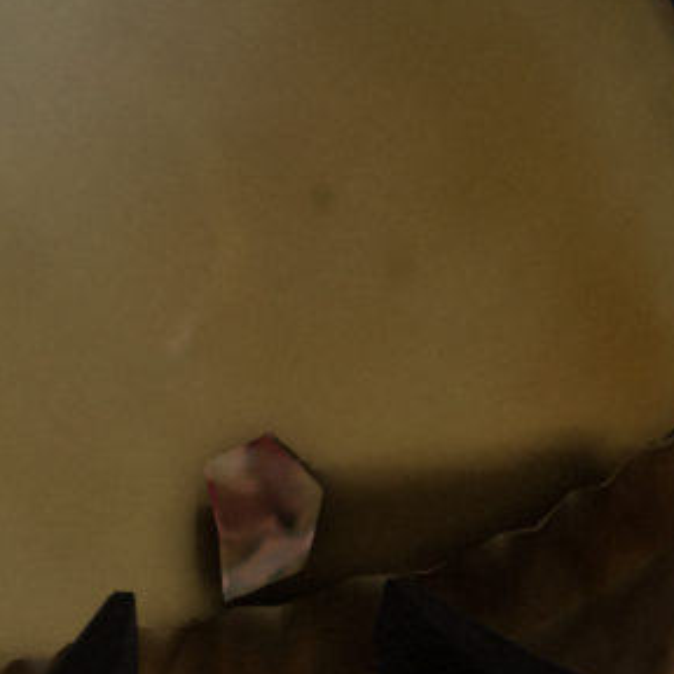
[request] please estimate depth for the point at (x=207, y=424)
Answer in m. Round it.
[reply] 0.11 m.
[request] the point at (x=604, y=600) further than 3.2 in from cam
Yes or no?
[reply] Yes.
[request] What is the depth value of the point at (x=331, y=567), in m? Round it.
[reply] 0.13 m.
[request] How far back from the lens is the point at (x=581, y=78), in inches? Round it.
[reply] 4 in.
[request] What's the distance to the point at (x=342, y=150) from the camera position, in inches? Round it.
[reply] 4 in.
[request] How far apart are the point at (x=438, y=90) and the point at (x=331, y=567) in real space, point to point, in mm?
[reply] 97 mm.
